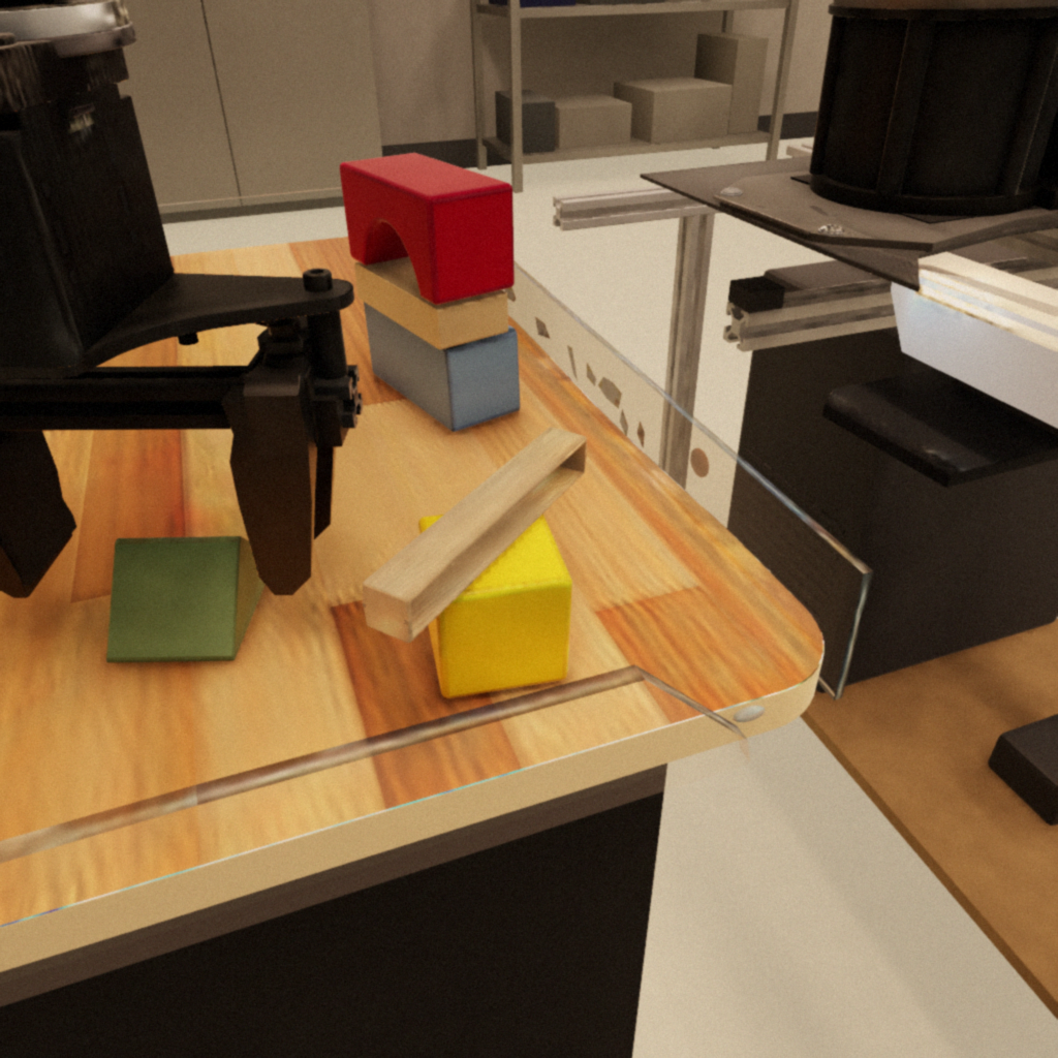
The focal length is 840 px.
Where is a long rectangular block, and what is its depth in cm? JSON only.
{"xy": [435, 563], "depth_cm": 15.2}
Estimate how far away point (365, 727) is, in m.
0.174
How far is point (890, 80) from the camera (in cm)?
31.0
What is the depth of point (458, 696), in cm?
17.8
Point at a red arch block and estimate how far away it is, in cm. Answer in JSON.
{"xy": [441, 244], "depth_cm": 24.1}
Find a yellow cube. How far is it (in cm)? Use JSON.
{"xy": [500, 613], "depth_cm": 16.7}
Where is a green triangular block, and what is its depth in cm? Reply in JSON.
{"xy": [152, 595], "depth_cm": 19.2}
